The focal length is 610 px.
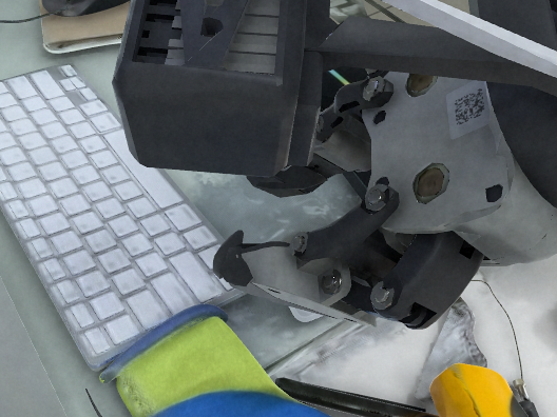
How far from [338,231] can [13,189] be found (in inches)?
11.82

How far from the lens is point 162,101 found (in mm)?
106

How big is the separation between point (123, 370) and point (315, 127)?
0.840ft

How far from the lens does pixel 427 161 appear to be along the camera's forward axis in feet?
0.605

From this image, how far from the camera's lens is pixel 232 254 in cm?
22.0

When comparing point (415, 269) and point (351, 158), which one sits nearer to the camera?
point (415, 269)

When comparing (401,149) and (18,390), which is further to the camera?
(18,390)

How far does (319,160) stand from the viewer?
24.9 centimetres

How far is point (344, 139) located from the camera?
236 millimetres

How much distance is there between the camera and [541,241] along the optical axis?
0.558ft

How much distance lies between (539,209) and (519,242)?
0.010 meters

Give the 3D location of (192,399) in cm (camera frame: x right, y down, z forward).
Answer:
(-4.6, 10.1, 32.1)

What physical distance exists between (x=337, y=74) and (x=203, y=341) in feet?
0.869

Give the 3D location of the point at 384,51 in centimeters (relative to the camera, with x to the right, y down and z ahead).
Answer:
(2.0, -3.0, 11.8)

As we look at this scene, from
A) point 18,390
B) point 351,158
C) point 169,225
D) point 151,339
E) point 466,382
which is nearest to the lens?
point 351,158

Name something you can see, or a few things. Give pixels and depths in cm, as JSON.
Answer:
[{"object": "brown notebook", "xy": [78, 37], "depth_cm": 54.5}]

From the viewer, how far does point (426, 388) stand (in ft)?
1.190

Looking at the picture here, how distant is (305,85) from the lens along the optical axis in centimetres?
11.4
